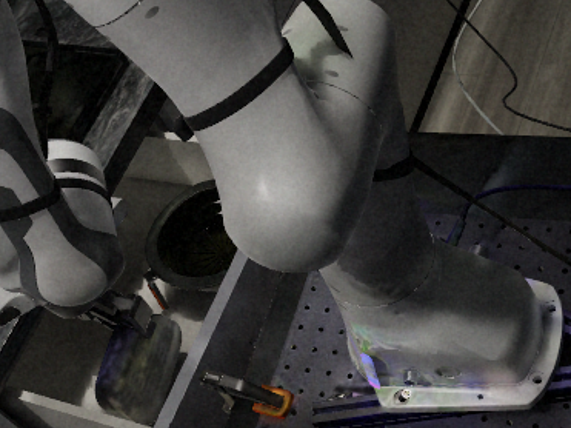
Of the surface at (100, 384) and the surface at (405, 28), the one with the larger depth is the surface at (405, 28).
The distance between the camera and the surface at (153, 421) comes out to 1.28 meters.
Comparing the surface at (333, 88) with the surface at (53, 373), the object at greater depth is the surface at (53, 373).
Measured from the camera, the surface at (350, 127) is 0.75 meters away.
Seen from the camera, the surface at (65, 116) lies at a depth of 1.38 meters.
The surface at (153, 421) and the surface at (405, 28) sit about 1.21 meters from each other.
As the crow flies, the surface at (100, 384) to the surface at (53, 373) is 0.20 meters.
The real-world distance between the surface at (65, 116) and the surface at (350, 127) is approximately 0.72 meters.
